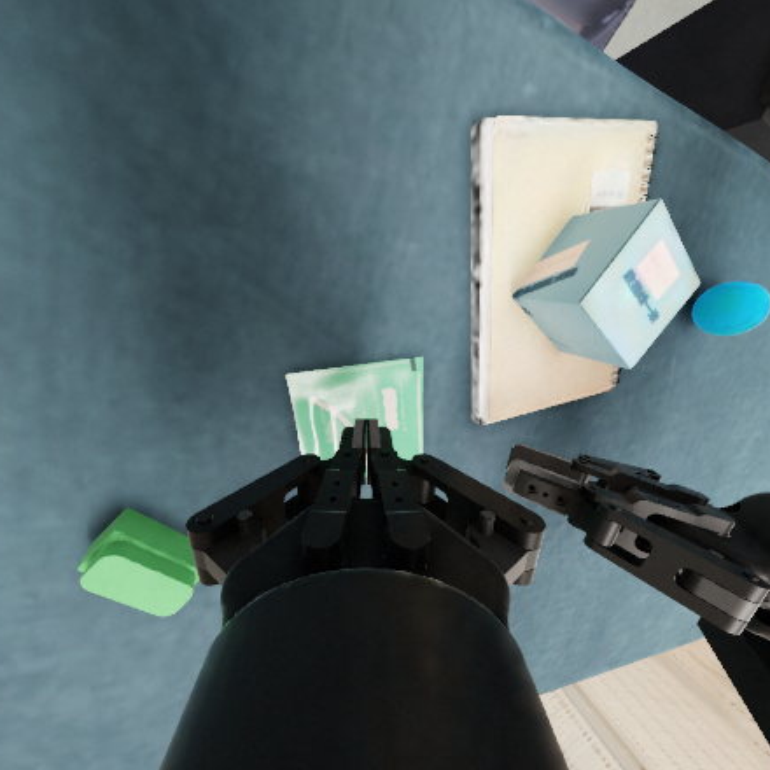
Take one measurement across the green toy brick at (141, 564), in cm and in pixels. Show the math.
Real size ≈ 6.9 cm
Endpoints: (92, 542), (193, 588)
Apparent size = sqrt((193 - 92)^2 + (588 - 542)^2) = 111 px
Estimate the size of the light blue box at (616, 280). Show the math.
Real size ≈ 9.5 cm
Endpoints: (558, 232), (668, 322)
Apparent size = sqrt((668 - 558)^2 + (322 - 232)^2) = 142 px
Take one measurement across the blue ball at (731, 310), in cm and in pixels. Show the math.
Real size ≈ 4.8 cm
Endpoints: (731, 282), (731, 335)
Apparent size = 335 - 282 = 53 px
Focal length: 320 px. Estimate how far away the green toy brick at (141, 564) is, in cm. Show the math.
Depth = focal length * real size / apparent size = 320 * 6.9 / 111 = 19.9 cm
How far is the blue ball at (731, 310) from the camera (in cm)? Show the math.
Depth = focal length * real size / apparent size = 320 * 4.8 / 53 = 29.0 cm
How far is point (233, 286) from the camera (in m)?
0.192
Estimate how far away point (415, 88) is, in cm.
19.1
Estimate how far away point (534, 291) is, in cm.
22.5
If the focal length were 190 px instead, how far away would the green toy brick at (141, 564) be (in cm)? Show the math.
Depth = focal length * real size / apparent size = 190 * 6.9 / 111 = 11.8 cm
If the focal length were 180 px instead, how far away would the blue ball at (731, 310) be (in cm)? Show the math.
Depth = focal length * real size / apparent size = 180 * 4.8 / 53 = 16.3 cm
